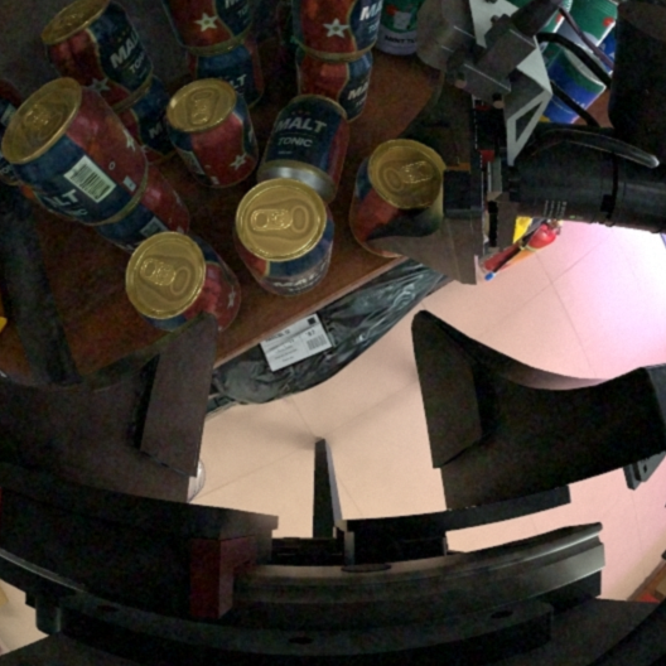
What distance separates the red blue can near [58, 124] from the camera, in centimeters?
roughly 11.2 centimetres
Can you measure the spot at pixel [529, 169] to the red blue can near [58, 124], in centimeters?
roughly 23.4 centimetres
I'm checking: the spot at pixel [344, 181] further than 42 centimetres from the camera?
no
